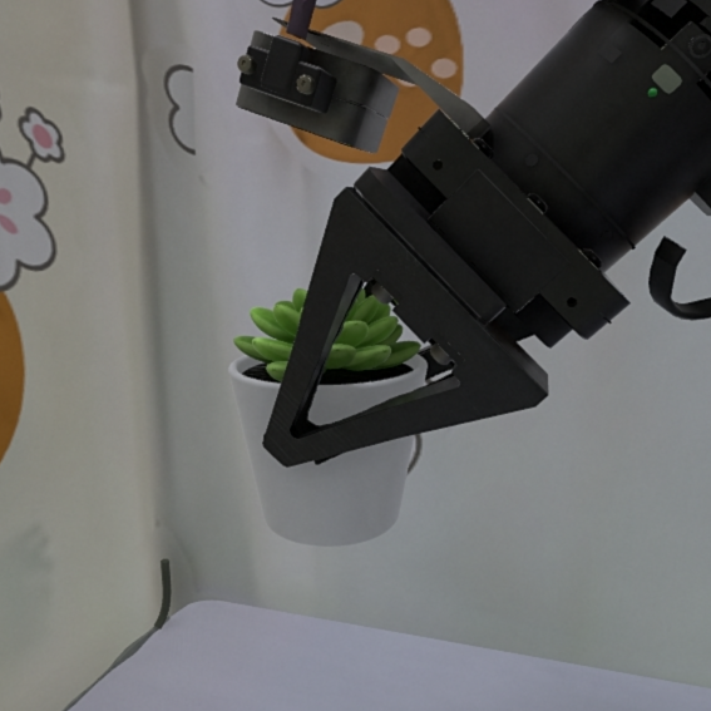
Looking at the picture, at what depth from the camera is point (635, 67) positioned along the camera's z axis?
174 mm

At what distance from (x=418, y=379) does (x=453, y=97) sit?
0.084 meters

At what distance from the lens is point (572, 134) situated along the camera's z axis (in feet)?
0.592

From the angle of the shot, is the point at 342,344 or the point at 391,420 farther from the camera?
the point at 342,344

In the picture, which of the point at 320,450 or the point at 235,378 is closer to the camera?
the point at 320,450

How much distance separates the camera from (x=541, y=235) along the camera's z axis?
165mm

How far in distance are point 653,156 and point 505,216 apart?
0.147 ft

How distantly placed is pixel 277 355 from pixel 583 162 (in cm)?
10.2

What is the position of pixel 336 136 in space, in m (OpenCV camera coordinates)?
(-0.006, -0.065, 0.212)

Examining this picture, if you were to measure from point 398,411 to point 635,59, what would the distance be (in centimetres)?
10.4

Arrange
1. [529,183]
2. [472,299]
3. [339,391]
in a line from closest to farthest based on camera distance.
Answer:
1. [472,299]
2. [529,183]
3. [339,391]

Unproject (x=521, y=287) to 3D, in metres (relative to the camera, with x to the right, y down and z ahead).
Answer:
(0.039, -0.016, 0.169)

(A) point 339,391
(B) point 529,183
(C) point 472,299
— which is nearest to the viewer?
(C) point 472,299

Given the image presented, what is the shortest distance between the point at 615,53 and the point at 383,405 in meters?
0.106

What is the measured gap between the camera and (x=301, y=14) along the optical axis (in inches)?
7.43

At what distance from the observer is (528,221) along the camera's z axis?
0.542 ft

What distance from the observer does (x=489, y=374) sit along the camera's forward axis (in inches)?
6.58

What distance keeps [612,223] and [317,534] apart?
0.127m

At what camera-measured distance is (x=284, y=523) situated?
0.754 feet

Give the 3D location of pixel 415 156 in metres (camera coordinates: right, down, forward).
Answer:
(0.014, -0.047, 0.169)

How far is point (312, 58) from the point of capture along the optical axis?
208 mm

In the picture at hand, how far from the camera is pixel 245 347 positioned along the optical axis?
0.756ft

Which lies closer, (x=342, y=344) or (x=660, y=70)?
(x=660, y=70)
